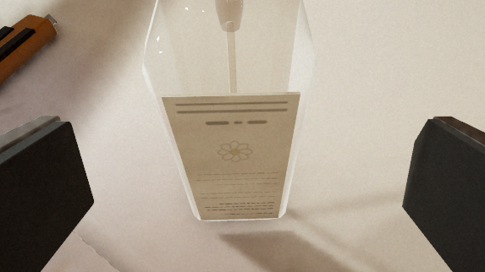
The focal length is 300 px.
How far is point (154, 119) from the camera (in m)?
0.20
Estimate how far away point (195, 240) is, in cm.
15.4
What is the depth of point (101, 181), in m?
0.17
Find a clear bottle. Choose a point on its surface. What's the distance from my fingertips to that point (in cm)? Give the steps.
Where the fingertips would meet: pixel (247, 163), depth: about 7.4 cm
Clear bottle: pixel (207, 88), depth: about 8.2 cm
Forward = object depth - fingertip depth = 8.2 - 7.4 = 0.8 cm
Right of the fingertips: about -1.1 cm
Down from the fingertips: about -2.1 cm
Straight-line distance = sqrt(forward^2 + right^2 + down^2) = sqrt(0.8^2 + (-1.1)^2 + (-2.1)^2) = 2.5 cm
